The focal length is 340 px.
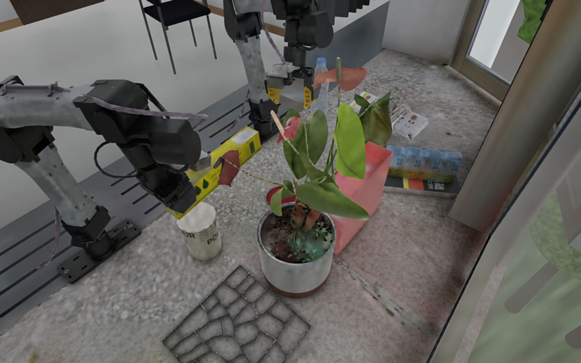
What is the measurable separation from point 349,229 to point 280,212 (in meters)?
0.321

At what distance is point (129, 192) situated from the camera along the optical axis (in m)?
1.036

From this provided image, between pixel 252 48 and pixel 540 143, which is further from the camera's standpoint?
pixel 252 48

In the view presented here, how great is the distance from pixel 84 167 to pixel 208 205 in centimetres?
188.7

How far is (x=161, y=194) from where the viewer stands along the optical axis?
2.012ft

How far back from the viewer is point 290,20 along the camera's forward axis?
2.653 feet

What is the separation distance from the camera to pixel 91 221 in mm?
768

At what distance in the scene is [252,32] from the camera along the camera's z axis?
100.8cm

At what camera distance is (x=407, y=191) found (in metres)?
1.010

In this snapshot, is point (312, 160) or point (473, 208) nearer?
point (312, 160)

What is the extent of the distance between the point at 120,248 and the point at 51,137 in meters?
0.351

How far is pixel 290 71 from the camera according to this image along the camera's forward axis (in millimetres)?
772

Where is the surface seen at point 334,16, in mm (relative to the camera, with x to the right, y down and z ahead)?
(218, -825, 1719)

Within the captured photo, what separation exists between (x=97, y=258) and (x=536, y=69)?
1017mm

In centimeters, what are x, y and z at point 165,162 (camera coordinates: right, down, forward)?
(-20.0, -3.1, 55.2)

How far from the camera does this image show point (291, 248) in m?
0.712

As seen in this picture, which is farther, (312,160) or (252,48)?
(252,48)
